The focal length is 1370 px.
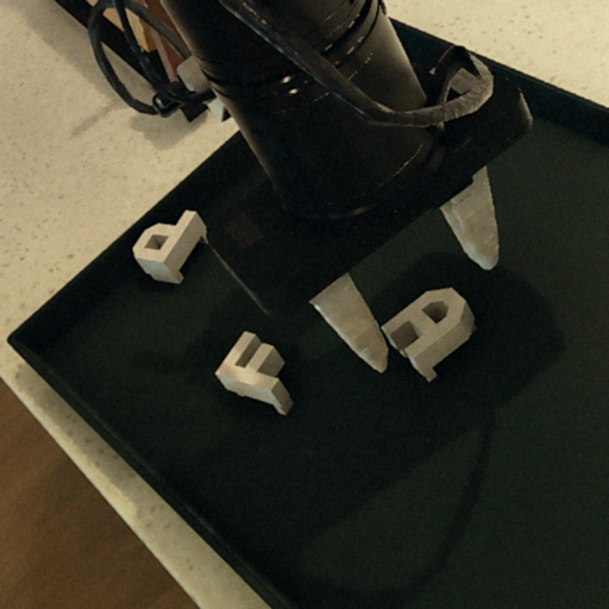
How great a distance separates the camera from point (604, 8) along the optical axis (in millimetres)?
630

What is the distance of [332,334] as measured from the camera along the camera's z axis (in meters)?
0.561

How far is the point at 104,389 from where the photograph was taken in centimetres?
59.6

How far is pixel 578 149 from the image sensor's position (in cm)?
57.1

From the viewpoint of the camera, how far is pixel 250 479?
0.529 m

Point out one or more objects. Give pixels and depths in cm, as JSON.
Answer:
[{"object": "letter", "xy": [422, 311], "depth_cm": 52.6}]

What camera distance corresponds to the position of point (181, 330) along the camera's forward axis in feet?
1.970

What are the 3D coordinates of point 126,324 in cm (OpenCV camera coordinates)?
(-8.0, 0.9, 61.8)

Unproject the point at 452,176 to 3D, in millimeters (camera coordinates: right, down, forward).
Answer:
(48, -41, 444)

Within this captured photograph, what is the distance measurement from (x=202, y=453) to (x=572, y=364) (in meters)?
0.151

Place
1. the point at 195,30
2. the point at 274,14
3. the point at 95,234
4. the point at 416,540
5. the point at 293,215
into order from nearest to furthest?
the point at 274,14 < the point at 195,30 < the point at 293,215 < the point at 416,540 < the point at 95,234

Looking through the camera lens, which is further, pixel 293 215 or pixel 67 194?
pixel 67 194

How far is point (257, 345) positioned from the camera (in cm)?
55.7

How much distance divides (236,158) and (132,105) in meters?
0.149

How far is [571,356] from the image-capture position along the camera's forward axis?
504 mm

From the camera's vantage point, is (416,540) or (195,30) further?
(416,540)

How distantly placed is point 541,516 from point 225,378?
14.5 centimetres

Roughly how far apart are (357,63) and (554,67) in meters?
0.243
